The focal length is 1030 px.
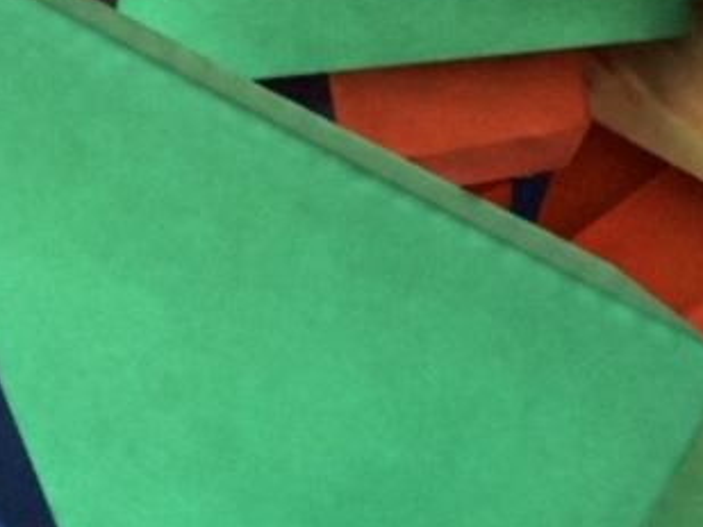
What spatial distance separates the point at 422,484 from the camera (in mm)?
77

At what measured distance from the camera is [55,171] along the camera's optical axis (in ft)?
0.237

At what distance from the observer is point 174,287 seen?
74mm

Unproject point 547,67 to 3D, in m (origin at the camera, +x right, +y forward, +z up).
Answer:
(0.029, 0.151, 0.029)

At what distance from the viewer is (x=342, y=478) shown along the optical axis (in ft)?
0.251

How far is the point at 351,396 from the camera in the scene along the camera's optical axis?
0.247 feet

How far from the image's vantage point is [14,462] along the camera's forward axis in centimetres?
13.8

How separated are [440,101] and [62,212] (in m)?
0.089

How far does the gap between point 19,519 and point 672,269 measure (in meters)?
0.098

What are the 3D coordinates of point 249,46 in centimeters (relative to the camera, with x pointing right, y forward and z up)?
(-1.4, 14.4, 3.1)

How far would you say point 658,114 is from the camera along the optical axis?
15.2cm

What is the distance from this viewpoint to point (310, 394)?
0.075 metres

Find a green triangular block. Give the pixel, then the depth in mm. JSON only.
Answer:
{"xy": [453, 407], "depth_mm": 76}
